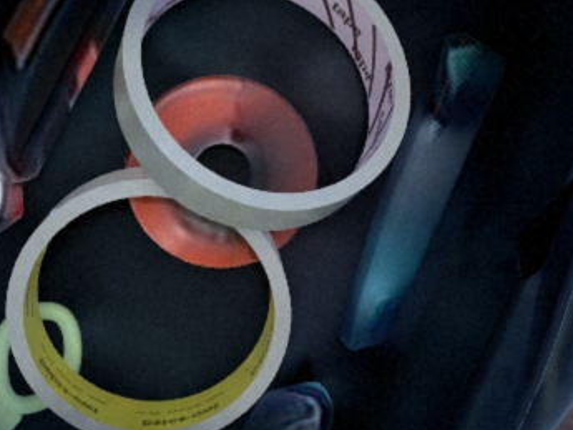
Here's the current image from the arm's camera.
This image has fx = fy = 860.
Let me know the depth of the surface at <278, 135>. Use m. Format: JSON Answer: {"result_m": 0.307}
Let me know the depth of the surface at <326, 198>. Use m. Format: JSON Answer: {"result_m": 0.269}
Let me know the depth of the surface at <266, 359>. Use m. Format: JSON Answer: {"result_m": 0.295}
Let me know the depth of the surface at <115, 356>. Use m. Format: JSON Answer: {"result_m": 0.325}
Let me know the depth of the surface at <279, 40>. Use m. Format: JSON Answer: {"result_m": 0.318}
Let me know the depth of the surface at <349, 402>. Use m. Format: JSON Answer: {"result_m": 0.340}
